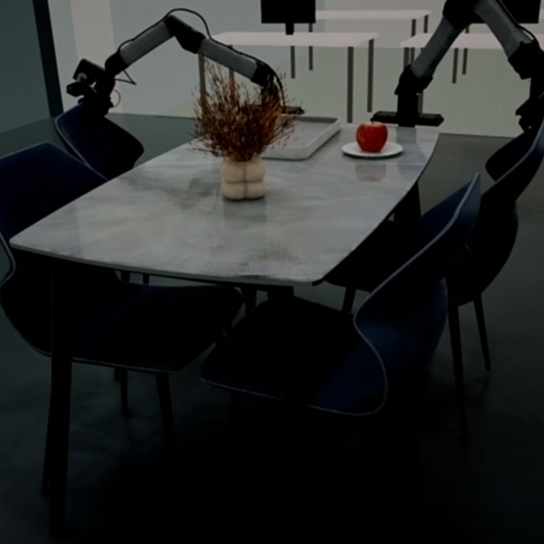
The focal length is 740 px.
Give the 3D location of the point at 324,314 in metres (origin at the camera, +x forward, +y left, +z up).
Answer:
(1.715, -0.121, -0.099)

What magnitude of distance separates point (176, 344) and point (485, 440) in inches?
36.55

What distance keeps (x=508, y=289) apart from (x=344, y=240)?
1.692 m

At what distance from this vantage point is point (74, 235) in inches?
56.60

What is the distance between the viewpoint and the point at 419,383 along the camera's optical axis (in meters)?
2.271

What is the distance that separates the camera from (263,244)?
1.364 m

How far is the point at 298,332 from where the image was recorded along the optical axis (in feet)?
5.349

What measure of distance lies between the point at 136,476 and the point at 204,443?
0.213 meters

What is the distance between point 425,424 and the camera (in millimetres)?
2073

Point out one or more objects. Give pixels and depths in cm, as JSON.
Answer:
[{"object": "red apple", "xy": [366, 137], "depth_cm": 191.1}, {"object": "red brown dried twigs", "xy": [239, 148], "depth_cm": 154.1}, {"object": "white plate", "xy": [393, 147], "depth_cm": 196.8}, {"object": "blue chair", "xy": [505, 168], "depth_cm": 197.6}]

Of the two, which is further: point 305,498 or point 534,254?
point 534,254

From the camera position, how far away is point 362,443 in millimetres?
1461

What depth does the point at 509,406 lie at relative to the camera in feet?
7.040

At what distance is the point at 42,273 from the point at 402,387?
918 millimetres

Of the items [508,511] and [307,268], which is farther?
[508,511]

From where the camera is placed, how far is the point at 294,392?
1332 millimetres

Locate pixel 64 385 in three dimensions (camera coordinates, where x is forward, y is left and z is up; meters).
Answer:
(1.544, 0.434, -0.237)
